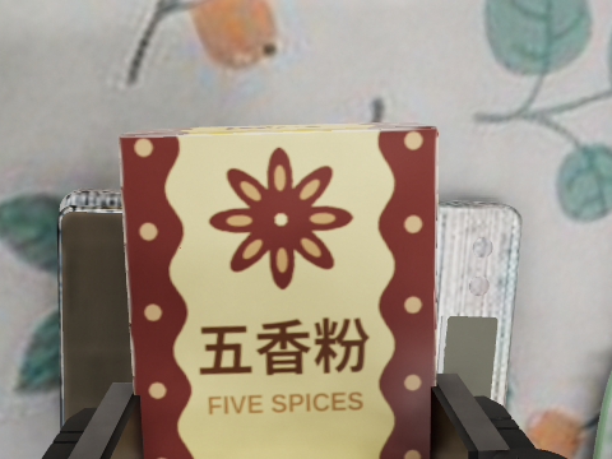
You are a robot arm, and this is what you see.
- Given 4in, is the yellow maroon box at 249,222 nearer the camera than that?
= No
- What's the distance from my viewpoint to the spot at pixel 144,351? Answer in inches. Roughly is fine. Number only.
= 6
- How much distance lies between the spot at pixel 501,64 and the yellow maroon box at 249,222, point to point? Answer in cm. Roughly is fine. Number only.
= 11
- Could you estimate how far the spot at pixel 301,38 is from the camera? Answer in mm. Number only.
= 208
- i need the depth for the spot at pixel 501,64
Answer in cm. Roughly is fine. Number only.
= 21
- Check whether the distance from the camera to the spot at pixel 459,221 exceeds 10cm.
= Yes
